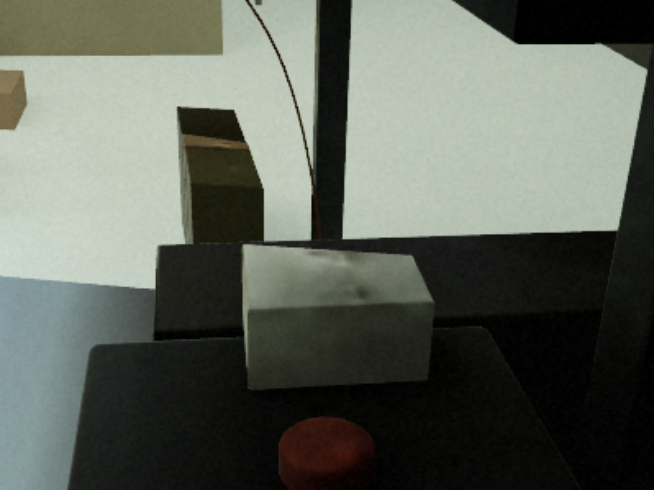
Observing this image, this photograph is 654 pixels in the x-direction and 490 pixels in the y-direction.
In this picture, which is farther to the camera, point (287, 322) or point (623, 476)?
point (287, 322)

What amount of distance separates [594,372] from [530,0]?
0.760ft

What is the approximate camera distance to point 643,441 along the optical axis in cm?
46.4

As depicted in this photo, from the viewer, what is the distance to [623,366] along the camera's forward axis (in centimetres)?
46.3

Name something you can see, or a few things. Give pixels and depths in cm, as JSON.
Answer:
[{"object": "light grey rectangular block", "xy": [322, 326], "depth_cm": 52.9}, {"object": "dark red short cylinder", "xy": [327, 471], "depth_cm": 44.6}]

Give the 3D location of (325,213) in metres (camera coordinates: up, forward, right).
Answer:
(0.053, 1.615, -0.003)

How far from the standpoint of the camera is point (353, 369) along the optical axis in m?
0.544

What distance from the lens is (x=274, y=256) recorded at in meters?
0.580

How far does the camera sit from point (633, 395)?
0.453 metres

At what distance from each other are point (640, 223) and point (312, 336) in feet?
0.618

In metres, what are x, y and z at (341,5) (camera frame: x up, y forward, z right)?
(0.368, 1.474, 0.023)

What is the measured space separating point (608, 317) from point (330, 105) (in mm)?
1099

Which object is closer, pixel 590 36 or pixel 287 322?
pixel 590 36

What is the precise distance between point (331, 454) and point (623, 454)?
146 mm

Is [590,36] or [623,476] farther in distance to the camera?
[623,476]

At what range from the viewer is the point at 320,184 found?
159.1 centimetres

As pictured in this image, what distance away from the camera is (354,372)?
1.789 ft

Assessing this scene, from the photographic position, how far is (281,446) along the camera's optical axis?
1.520ft
